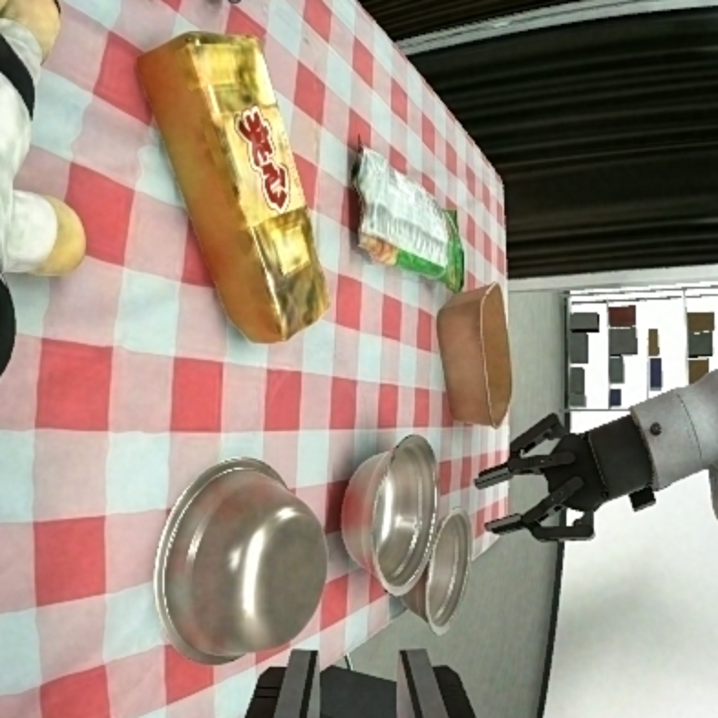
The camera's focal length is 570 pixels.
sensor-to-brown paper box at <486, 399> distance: 617 millimeters
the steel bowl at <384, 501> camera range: 501 millimeters
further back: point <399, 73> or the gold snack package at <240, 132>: Point <399, 73>
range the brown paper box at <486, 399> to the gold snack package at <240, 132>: 436 millimeters
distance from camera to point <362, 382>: 471 millimeters
